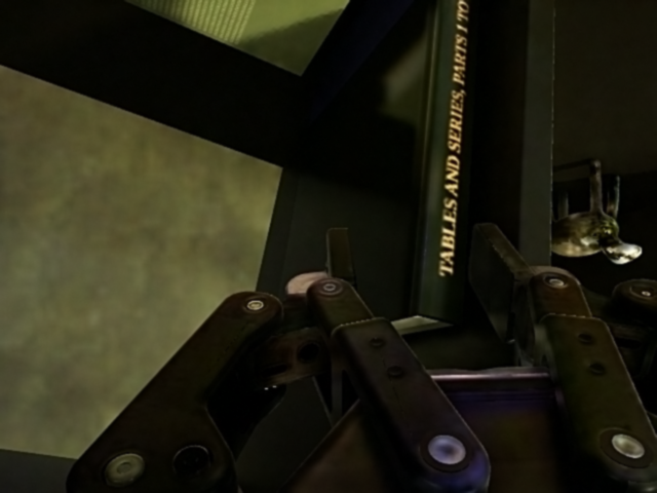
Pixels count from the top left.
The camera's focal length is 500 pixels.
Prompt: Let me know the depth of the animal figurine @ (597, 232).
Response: 0.451 m or so.

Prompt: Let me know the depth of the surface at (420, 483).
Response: 0.068 m or so.

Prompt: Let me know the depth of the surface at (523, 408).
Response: 0.088 m or so.

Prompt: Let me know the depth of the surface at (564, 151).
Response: 0.469 m or so.

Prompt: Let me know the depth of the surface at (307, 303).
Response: 0.121 m or so.

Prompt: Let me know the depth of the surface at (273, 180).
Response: 0.603 m or so.

